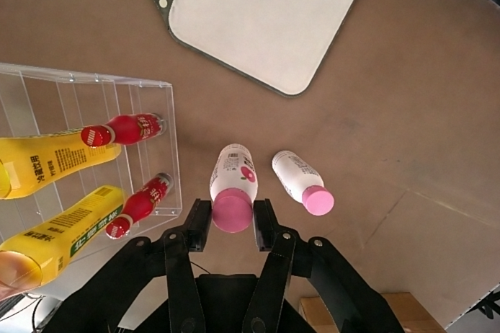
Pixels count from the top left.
Operator: Which sits nearest the claw tips: the bottle @ (238, 171) or the white bottle @ (295, 171)? Answer in a sentence.
Robot: Between the bottle @ (238, 171) and the white bottle @ (295, 171), the closer to the fingers is the bottle.
